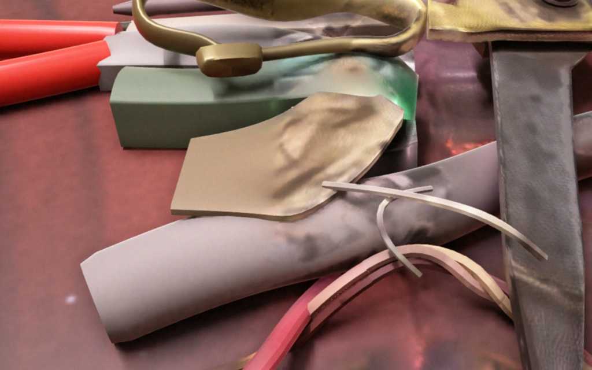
Looking through the camera, the long rod at 167,285 is about 119 mm away.
The scene depth at the point at 324,307 is 126 mm.
The scene depth at the beige scrap at 220,176 is 133 mm.
Measured from the camera, the point at 421,155 sits behind the partly stripped wire at 435,258 by 44 mm.
The range from the camera to the point at 445,270 is 128 mm.
